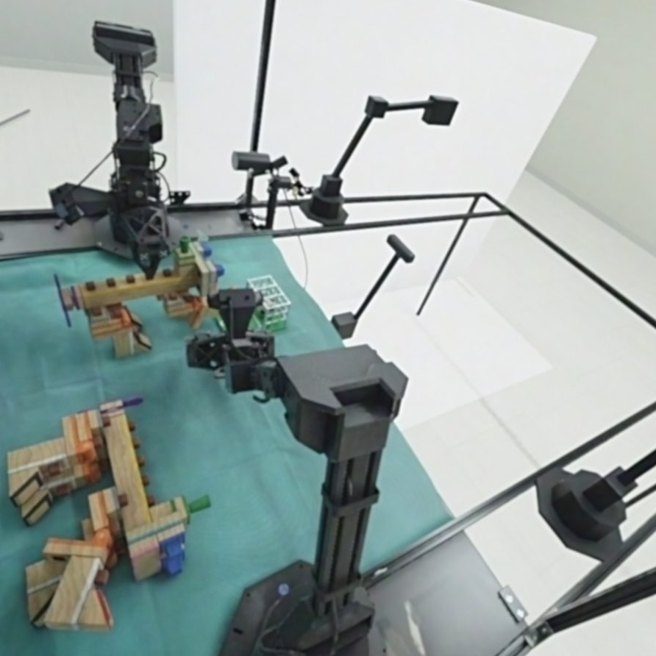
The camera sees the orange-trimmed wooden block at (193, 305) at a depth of 84 centimeters.
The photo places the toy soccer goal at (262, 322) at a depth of 97 centimeters.
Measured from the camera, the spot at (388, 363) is 36 centimeters away.
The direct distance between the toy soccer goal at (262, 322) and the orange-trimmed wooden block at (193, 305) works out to 18 centimeters.
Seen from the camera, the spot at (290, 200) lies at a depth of 137 centimeters.
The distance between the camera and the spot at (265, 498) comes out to 70 centimeters.
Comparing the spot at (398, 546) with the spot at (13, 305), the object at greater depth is the spot at (13, 305).
